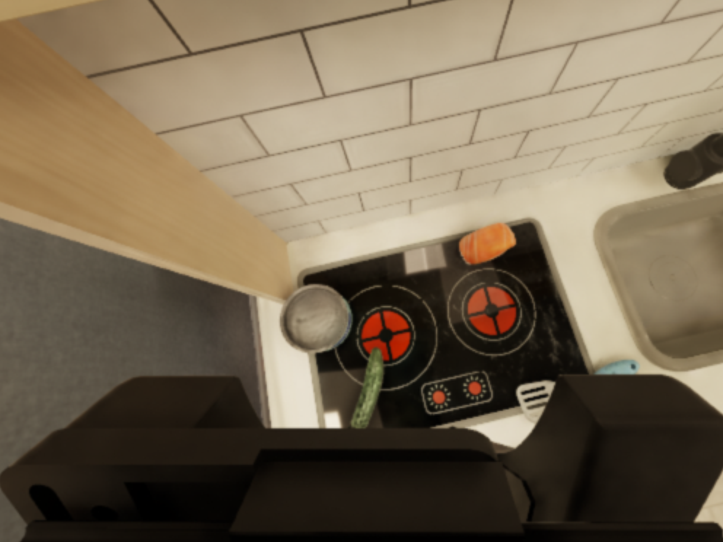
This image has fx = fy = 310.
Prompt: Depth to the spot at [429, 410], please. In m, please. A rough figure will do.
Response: 0.29 meters.

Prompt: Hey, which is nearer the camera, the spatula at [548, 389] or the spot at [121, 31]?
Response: The spot at [121, 31].

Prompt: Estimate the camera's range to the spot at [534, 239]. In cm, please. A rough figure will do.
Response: 31 centimeters.

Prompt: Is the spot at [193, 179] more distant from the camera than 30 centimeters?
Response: No.

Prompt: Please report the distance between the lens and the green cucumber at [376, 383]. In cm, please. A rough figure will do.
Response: 29 centimeters.

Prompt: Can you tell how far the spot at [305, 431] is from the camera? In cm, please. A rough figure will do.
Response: 4 centimeters.

